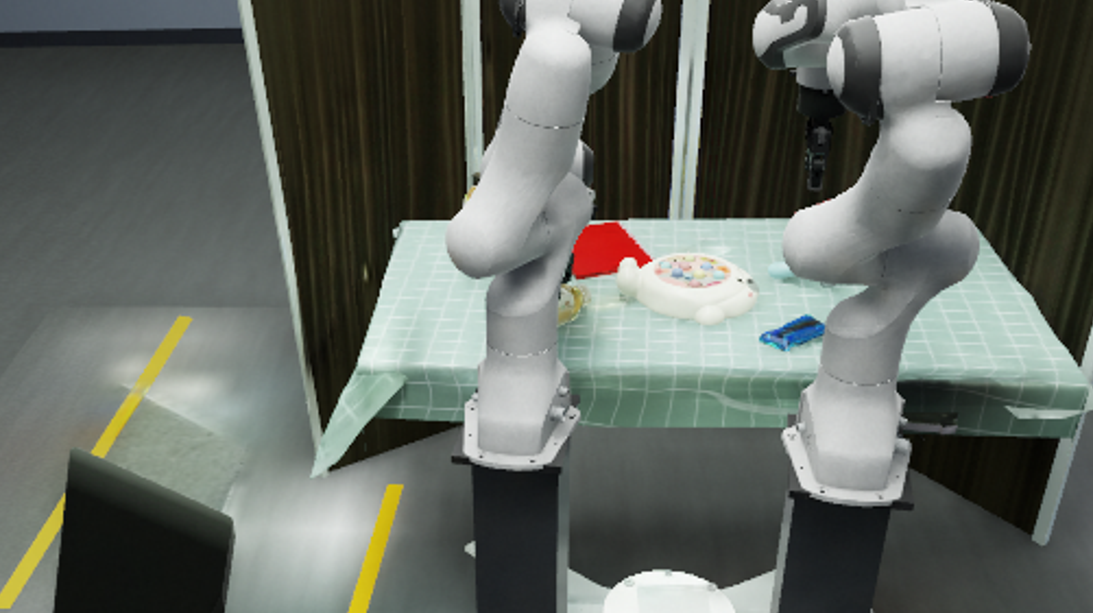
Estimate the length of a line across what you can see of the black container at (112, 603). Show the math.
Actual size ~ 39.4 cm
Edges: (58, 560), (228, 577)
Size in pixels = sqrt((228 - 58)**2 + (577 - 560)**2) = 171 px
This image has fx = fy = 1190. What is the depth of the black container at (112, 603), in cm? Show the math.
Depth = focal length * actual size / size in pixels = 1190 * 39.4 / 171 = 274.2 cm
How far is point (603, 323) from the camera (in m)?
2.176
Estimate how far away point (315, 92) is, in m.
2.522
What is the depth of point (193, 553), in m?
2.676
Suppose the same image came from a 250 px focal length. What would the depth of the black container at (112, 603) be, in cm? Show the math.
Depth = focal length * actual size / size in pixels = 250 * 39.4 / 171 = 57.6 cm
